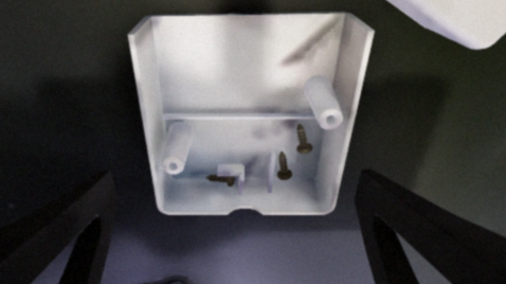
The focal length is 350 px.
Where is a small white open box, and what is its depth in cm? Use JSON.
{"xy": [253, 88], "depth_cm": 10.9}
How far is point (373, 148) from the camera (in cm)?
12.4
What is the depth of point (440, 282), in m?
0.166
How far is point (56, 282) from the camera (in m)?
0.172
